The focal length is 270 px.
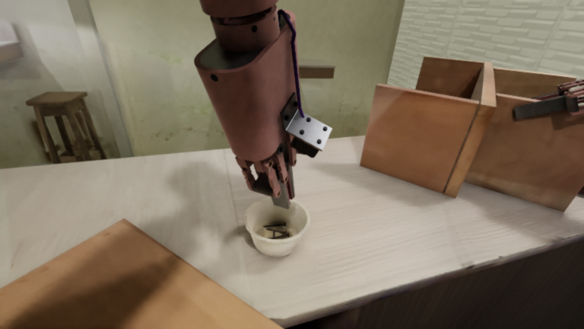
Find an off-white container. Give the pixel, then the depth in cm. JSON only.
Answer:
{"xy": [267, 217], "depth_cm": 41.1}

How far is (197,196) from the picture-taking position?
0.471 metres

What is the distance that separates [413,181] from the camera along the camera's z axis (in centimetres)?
53.2

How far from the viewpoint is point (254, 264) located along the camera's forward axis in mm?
354

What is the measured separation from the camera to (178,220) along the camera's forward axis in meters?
0.419

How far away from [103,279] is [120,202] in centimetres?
17.6

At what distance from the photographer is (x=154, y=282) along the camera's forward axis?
11.93 inches

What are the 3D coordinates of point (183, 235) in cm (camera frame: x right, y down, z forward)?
(-15.9, 10.4, 39.2)

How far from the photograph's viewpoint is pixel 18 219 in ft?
1.330

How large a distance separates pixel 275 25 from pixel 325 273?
0.971ft

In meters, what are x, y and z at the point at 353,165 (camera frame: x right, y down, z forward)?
(0.137, 0.003, 0.588)

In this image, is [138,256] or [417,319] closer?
[138,256]

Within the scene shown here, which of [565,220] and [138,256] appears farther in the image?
[565,220]

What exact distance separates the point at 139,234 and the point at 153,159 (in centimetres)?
25.2

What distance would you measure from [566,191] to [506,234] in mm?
153

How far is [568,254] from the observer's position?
0.464m

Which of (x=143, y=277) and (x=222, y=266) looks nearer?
(x=143, y=277)

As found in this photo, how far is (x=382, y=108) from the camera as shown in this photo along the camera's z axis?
19.99 inches
